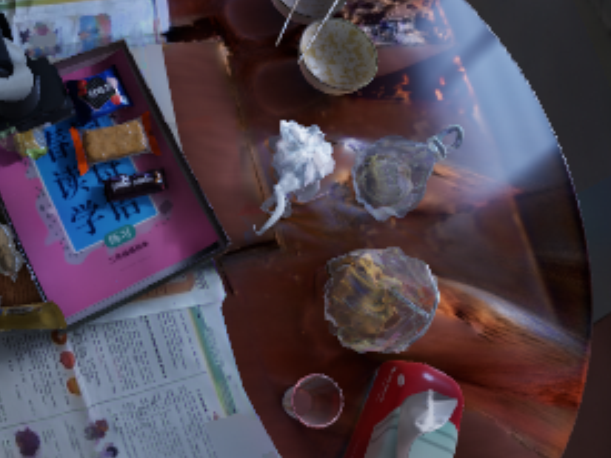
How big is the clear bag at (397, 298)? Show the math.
Actual size ~ 14.2 cm
Edges: (324, 304), (439, 296)
Apparent size = sqrt((439 - 324)**2 + (304 - 296)**2) = 115 px
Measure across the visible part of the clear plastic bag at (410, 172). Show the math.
Actual size ~ 9.3 cm
Edges: (404, 137), (416, 206)
Apparent size = sqrt((416 - 404)**2 + (206 - 137)**2) = 70 px
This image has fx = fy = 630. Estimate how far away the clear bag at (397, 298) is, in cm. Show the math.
Depth = focal length * actual size / apparent size = 630 * 14.2 / 115 = 77.8 cm
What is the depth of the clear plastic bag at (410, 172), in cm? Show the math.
Depth = focal length * actual size / apparent size = 630 * 9.3 / 70 = 83.7 cm
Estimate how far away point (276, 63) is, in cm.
90.1
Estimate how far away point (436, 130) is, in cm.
97.5
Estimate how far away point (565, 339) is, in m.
0.922
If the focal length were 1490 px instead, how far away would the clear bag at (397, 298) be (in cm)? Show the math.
Depth = focal length * actual size / apparent size = 1490 * 14.2 / 115 = 184.0 cm
